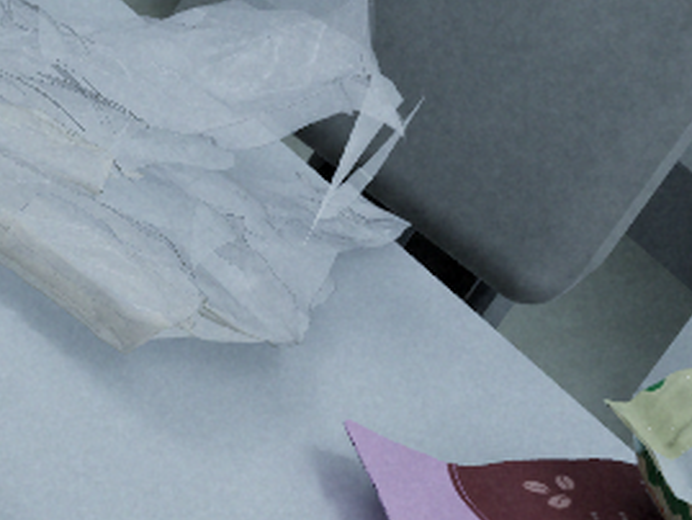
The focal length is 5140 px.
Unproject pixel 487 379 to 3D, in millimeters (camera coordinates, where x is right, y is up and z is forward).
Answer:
(51, -43, 1841)

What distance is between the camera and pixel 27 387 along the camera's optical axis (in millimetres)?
1600

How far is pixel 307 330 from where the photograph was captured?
177.8cm

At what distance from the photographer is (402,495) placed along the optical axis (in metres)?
1.656

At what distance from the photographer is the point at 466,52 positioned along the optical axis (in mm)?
2076

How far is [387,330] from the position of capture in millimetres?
1823

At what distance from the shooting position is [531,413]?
72.39 inches

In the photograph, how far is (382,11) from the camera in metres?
2.084

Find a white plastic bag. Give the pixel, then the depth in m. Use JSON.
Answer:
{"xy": [137, 240], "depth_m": 1.648}

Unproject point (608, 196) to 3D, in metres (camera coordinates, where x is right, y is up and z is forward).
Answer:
(0.106, 0.025, 2.076)

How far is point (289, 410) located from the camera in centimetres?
170.9
